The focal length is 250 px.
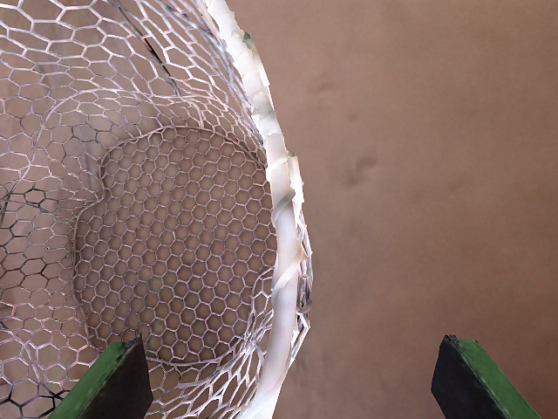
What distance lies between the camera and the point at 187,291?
496 millimetres

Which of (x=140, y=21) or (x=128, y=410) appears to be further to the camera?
(x=140, y=21)

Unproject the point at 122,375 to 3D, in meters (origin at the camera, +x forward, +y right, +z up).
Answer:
(0.065, -0.039, -0.042)

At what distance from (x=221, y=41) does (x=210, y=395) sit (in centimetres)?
43.5

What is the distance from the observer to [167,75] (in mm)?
382

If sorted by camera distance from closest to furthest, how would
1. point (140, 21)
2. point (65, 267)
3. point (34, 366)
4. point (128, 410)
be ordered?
point (128, 410), point (140, 21), point (34, 366), point (65, 267)

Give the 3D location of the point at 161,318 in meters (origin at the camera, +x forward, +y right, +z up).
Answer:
(0.498, -0.226, -0.210)

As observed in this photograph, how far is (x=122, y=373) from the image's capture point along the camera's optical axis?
65 mm

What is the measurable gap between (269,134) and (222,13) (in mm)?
57

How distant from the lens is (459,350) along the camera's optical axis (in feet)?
0.205

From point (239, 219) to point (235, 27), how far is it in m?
0.410

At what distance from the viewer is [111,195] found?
54.7 cm

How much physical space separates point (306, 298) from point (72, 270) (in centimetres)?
53.6

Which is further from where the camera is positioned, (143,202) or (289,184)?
(143,202)

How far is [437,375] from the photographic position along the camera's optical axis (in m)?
0.072

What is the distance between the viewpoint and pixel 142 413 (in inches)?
2.85

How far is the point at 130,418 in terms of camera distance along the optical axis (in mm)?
68

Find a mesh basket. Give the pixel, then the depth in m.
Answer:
(279, 165), 0.096 m
